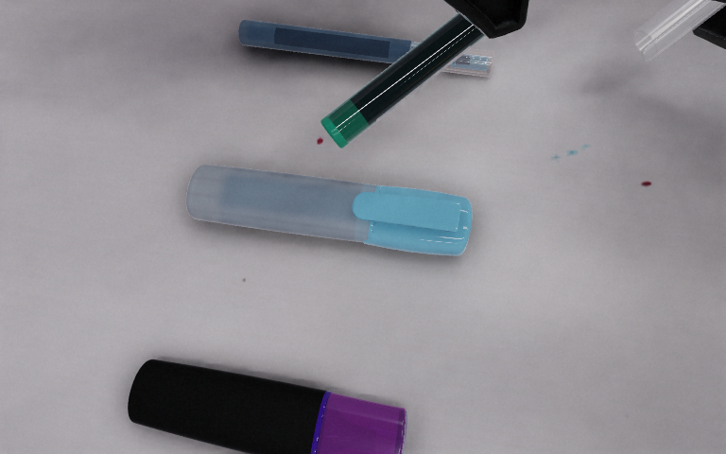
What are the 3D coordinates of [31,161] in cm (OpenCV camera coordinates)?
(-15.4, -3.1, 27.0)

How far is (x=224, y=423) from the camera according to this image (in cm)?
21.0

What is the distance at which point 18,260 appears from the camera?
25.6 cm

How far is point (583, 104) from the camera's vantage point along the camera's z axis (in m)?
0.250

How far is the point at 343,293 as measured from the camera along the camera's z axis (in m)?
0.236

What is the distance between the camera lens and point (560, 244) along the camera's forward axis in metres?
0.233

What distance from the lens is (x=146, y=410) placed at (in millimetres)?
217

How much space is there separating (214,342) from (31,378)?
7.8 cm

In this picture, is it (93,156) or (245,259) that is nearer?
(245,259)

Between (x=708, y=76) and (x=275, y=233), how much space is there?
0.197m

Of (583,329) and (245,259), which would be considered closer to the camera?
(583,329)

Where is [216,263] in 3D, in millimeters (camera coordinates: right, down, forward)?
(-62, 15, 246)

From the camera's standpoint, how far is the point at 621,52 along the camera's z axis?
0.256 meters

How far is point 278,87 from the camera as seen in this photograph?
268 mm

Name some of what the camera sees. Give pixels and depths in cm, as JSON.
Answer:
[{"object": "light blue pen cap", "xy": [418, 216], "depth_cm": 22.3}, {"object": "light blue highlighter", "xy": [214, 198], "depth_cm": 23.8}, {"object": "black highlighter", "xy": [164, 386], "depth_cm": 21.8}, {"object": "green pen", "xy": [381, 89], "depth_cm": 17.3}]

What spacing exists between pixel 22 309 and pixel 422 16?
0.723 ft

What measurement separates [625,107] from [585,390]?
120mm

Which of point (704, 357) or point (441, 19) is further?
point (441, 19)
